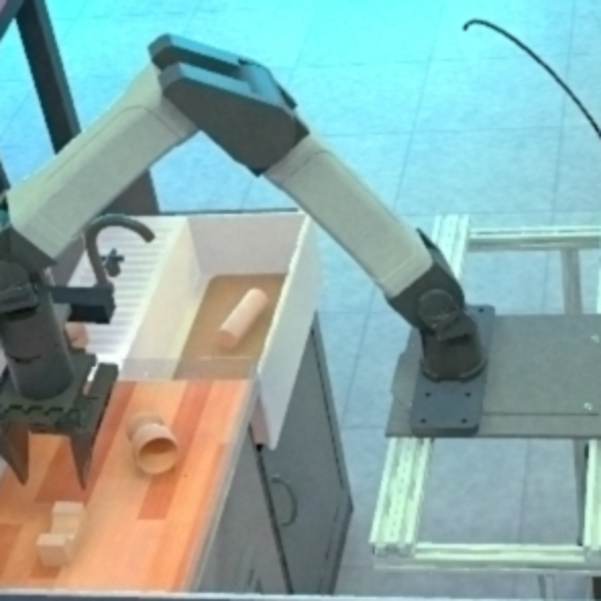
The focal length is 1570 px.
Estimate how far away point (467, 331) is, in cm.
152.4
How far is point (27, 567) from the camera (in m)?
1.557
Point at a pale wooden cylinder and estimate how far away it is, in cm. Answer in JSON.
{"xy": [249, 302], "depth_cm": 197.4}
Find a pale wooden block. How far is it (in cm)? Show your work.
Location: (76, 522)
Edges: (48, 566), (76, 503)
Apparent span = sqrt((76 - 48)^2 + (566 - 503)^2) = 69 px
True span ≈ 6.8 cm
Depth = focal length * true span / apparent span = 1570 * 6.8 / 69 = 154.7 cm
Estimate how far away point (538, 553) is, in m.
1.431
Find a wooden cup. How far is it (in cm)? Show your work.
Location: (145, 445)
Edges: (137, 413), (165, 470)
Apparent span = sqrt((165 - 137)^2 + (470 - 413)^2) = 64 px
True span ≈ 6.8 cm
Depth = focal length * true span / apparent span = 1570 * 6.8 / 64 = 166.8 cm
